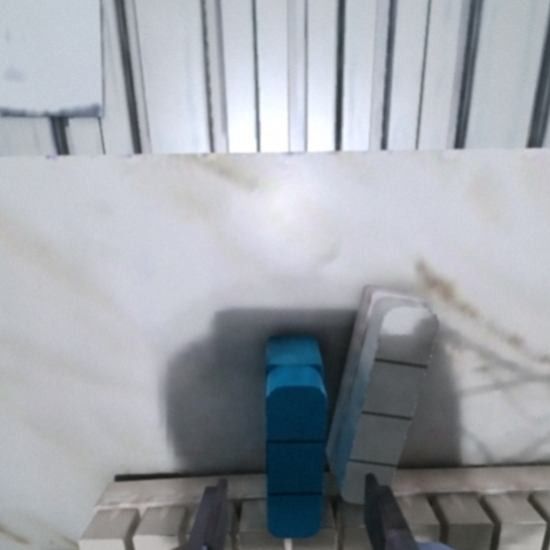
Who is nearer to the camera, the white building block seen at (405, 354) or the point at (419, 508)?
The white building block seen at (405, 354).

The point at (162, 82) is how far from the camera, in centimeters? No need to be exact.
17 centimeters.

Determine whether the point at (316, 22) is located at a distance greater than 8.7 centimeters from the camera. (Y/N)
Y.

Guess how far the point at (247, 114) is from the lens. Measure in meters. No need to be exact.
0.17 meters.

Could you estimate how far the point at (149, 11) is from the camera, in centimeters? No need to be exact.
16 centimeters.

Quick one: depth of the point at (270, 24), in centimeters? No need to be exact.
16 centimeters.

